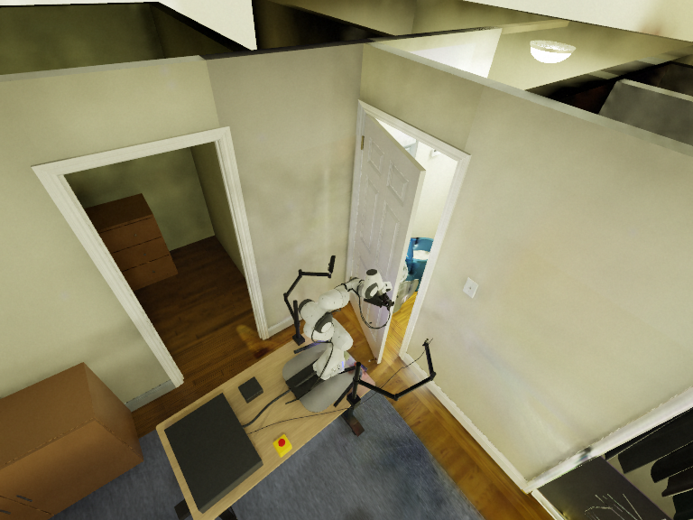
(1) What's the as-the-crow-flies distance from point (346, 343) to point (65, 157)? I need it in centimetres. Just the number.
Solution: 166
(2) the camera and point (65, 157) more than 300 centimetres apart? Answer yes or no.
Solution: no
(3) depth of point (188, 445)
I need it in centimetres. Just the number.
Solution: 184
